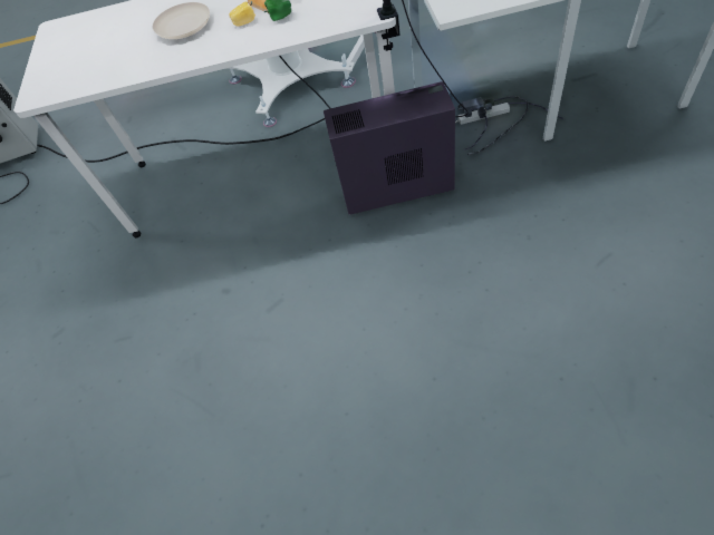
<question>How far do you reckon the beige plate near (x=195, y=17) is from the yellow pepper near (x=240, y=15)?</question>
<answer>0.7 feet</answer>
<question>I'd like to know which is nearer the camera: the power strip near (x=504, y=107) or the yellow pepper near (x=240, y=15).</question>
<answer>The yellow pepper</answer>
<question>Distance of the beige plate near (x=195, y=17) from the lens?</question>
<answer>6.8 feet</answer>
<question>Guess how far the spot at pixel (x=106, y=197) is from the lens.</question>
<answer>7.7 feet</answer>
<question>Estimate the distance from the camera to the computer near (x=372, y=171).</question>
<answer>7.3 feet</answer>
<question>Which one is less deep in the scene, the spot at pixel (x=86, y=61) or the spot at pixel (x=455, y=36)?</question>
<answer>The spot at pixel (x=86, y=61)</answer>
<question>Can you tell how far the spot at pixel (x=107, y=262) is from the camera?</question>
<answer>8.2 feet</answer>
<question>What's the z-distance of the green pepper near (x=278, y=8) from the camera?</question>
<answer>6.3 feet</answer>
